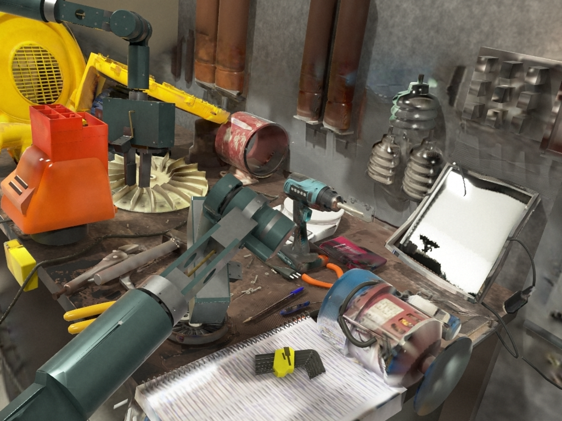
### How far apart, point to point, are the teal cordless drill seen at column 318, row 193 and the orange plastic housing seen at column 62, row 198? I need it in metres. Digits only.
0.450

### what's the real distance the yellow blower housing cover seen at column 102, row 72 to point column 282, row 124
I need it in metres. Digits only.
0.472

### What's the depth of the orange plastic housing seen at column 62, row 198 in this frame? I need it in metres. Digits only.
0.914

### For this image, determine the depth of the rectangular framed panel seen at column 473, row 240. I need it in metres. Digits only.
0.970

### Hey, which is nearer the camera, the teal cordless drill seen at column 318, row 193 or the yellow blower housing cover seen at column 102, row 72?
teal cordless drill

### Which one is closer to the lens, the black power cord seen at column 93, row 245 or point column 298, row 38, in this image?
black power cord seen at column 93, row 245

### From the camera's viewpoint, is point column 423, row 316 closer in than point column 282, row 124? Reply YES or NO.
YES

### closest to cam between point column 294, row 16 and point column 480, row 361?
point column 480, row 361

